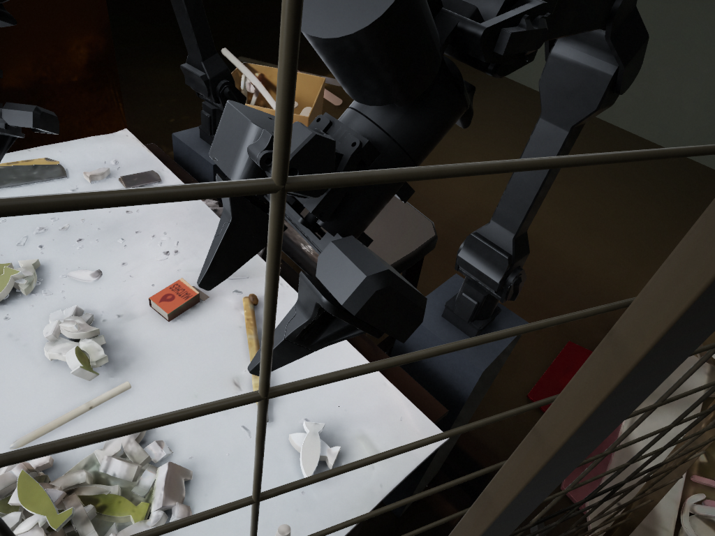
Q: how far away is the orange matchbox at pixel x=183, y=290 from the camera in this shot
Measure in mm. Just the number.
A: 659
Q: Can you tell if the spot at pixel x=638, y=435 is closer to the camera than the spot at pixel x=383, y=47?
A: No
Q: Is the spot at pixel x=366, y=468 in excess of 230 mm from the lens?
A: Yes
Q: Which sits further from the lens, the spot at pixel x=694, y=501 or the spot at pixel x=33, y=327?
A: spot at pixel x=694, y=501
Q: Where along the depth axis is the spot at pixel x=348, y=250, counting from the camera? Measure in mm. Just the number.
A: 246
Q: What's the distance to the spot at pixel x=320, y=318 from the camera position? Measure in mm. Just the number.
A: 278
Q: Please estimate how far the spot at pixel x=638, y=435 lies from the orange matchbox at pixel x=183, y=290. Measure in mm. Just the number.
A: 1158
